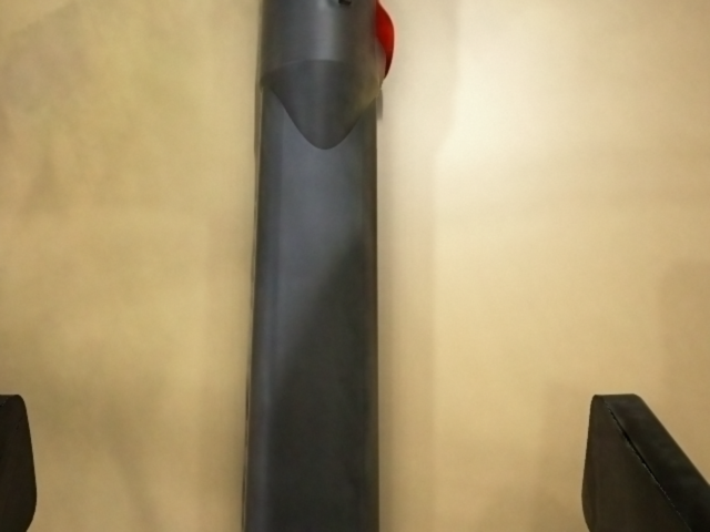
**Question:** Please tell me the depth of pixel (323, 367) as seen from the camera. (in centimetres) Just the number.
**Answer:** 19.5

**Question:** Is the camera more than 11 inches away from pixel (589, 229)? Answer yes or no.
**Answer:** No

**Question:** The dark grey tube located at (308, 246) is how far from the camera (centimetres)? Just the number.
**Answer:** 20.2

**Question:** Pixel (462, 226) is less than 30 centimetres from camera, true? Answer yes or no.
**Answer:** Yes

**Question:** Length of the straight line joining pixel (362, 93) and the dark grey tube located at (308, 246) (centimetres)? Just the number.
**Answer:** 4.5

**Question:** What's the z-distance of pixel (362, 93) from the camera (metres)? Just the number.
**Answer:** 0.213

